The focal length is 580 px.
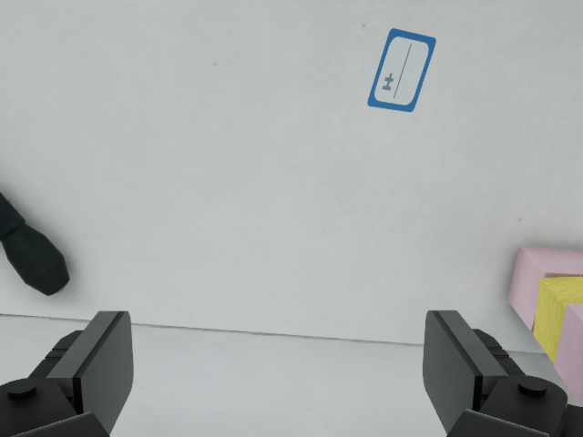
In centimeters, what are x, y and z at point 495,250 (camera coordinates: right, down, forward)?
(11.6, 1.8, 33.1)

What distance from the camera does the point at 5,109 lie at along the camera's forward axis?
11.74 inches

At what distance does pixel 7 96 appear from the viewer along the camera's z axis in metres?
0.296

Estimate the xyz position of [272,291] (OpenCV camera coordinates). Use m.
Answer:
(-0.011, 0.043, 0.338)

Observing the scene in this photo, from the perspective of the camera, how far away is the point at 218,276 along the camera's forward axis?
0.334 metres

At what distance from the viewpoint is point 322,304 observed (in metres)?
0.342

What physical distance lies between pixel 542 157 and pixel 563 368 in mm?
111

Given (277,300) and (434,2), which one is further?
(277,300)

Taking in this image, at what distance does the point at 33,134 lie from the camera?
303 mm

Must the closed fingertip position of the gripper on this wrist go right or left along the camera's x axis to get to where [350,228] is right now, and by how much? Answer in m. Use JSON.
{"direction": "right", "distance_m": 0.036}

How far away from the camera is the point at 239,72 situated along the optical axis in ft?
0.962

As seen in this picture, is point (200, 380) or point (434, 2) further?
point (200, 380)

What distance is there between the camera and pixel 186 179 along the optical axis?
0.313 metres

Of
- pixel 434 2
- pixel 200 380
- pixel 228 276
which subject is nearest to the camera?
pixel 434 2

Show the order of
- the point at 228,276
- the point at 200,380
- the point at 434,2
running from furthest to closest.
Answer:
the point at 228,276 > the point at 200,380 > the point at 434,2

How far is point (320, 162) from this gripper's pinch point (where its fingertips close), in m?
0.170

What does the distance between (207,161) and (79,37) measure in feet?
0.284

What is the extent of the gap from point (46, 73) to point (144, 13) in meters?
0.059

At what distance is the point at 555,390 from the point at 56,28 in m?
0.271

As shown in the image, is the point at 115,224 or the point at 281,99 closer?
the point at 281,99

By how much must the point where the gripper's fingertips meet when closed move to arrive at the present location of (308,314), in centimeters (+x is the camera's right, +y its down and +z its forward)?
(1.3, 2.5, 19.1)

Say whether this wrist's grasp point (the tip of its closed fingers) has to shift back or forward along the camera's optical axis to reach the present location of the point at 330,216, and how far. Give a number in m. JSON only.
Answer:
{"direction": "forward", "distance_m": 0.169}

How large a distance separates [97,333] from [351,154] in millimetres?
203

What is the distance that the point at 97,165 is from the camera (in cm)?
30.9

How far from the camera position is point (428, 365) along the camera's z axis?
0.147 metres

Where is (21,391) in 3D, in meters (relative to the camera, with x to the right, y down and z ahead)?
(-0.047, 0.030, 0.101)

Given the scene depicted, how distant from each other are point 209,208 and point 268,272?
51 millimetres
